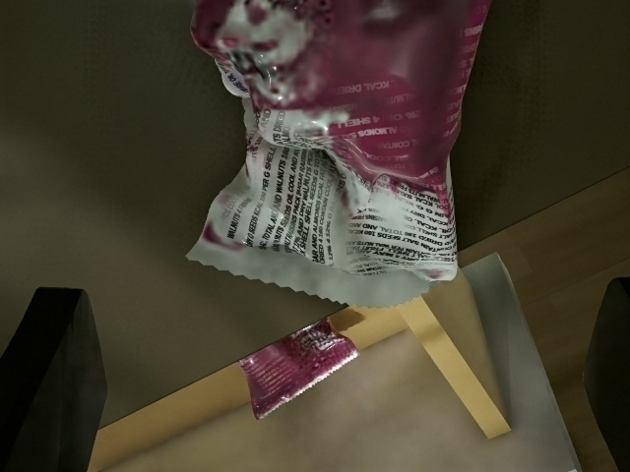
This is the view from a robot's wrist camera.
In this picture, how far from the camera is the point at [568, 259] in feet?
About 4.3 feet

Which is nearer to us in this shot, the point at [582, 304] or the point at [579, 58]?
The point at [579, 58]

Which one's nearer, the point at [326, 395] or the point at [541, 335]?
The point at [326, 395]

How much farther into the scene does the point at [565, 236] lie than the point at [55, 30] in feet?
About 3.6 feet

